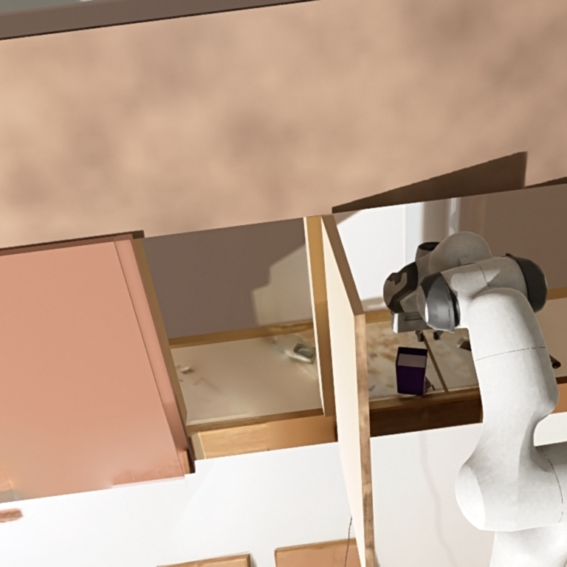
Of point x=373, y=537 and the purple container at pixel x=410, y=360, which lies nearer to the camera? Point x=373, y=537.
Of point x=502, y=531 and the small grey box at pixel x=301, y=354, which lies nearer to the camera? Point x=502, y=531.
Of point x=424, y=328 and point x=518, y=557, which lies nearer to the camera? Point x=518, y=557.
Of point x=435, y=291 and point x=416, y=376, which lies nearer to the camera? Point x=435, y=291.
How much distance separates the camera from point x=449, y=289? 100.5 centimetres.
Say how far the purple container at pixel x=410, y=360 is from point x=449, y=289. 55.2 centimetres.
